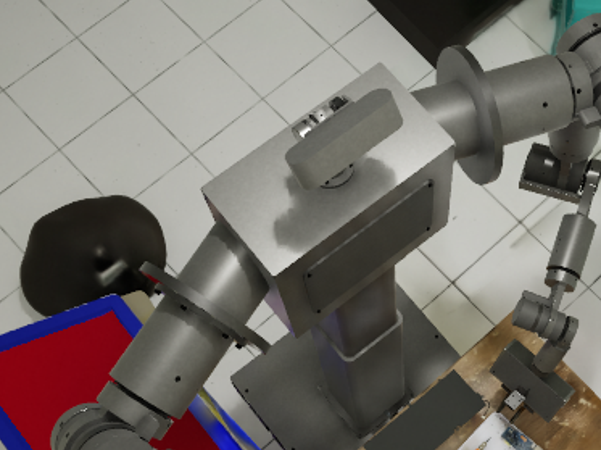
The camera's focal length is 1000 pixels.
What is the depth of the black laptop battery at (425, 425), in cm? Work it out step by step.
Physical size ≈ 12.1 cm
Edges: (407, 403), (441, 444)
Apparent size = √((441 − 407)² + (444 − 403)²) = 53 px
Distance from the camera = focal length × physical size ÷ apparent size = 1000 × 12.1 ÷ 53 = 228.3 cm
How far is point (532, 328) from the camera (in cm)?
190.5
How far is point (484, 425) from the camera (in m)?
2.250
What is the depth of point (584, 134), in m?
1.813
